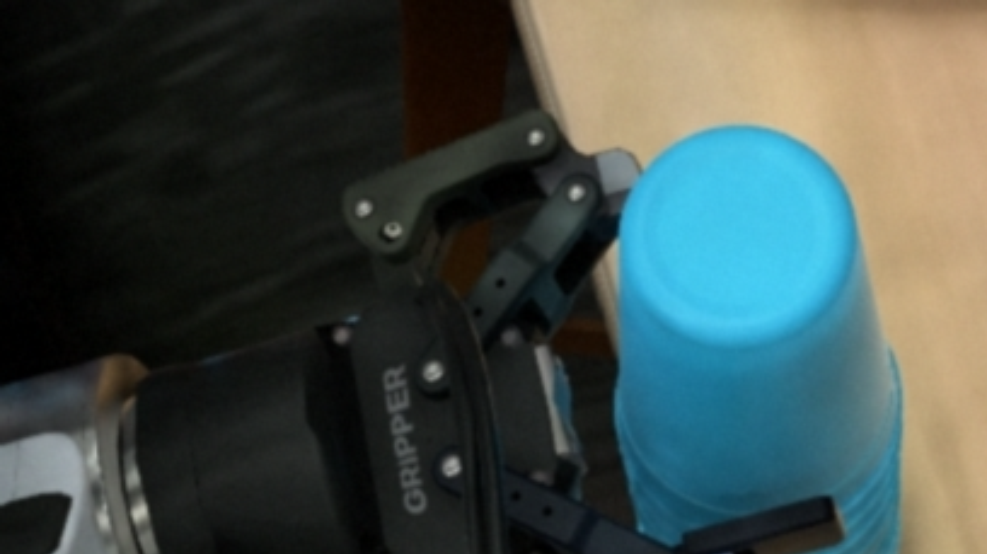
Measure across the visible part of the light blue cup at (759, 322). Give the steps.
Physical size ≈ 6.1 cm
Endpoints: (619, 336), (877, 311)
Apparent size = √((877 − 619)² + (336 − 311)²) = 259 px
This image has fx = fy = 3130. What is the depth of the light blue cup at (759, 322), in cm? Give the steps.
Distance from the camera = focal length × physical size ÷ apparent size = 3130 × 6.1 ÷ 259 = 73.7 cm
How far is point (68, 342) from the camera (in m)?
1.288
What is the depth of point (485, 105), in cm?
156.1
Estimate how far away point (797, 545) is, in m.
0.764
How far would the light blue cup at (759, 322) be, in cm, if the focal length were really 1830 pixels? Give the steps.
Distance from the camera = focal length × physical size ÷ apparent size = 1830 × 6.1 ÷ 259 = 43.1 cm
